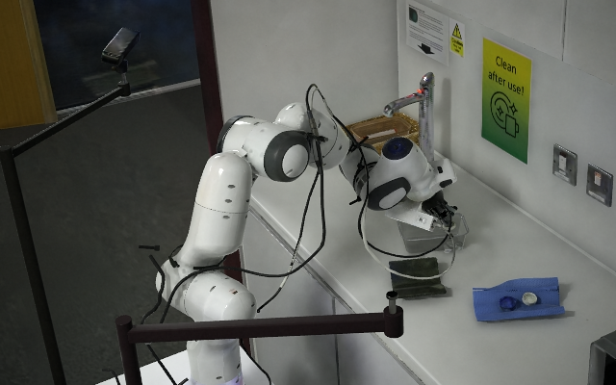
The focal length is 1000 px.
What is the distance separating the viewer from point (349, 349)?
8.112ft

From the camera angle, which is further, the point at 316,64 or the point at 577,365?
the point at 316,64

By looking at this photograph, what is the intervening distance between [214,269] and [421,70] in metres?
1.17

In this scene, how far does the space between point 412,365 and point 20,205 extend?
0.90 meters

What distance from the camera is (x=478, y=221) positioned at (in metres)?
2.62

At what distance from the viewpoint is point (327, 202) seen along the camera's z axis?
108.84 inches

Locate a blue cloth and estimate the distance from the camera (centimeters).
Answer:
(486,308), 226.7 centimeters

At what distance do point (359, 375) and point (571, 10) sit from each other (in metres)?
1.07

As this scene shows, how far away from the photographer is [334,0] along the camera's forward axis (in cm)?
284.9

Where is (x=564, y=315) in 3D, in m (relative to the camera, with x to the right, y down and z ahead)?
(0.577, 0.276, 2.245)

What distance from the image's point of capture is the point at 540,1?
6.213 ft

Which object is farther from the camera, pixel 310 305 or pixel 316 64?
pixel 316 64

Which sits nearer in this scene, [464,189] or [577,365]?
[577,365]

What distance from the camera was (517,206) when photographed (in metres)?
2.67

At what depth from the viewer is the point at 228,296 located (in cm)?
196.5

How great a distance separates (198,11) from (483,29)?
788 mm

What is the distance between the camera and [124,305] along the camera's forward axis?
3971mm

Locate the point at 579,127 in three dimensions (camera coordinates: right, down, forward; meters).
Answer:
(0.639, -0.153, 2.344)
